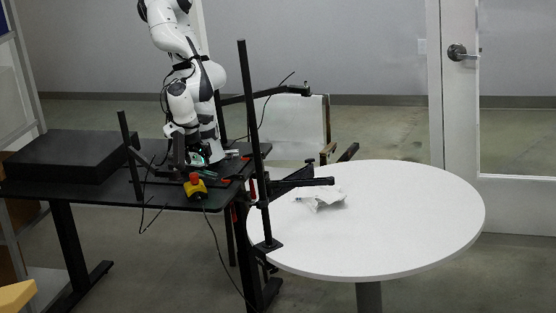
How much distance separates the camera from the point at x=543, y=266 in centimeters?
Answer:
Approximately 387 centimeters.
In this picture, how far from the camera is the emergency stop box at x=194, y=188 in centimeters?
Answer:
Approximately 312 centimeters.
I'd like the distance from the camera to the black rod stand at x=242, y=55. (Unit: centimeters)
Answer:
Approximately 262 centimeters.
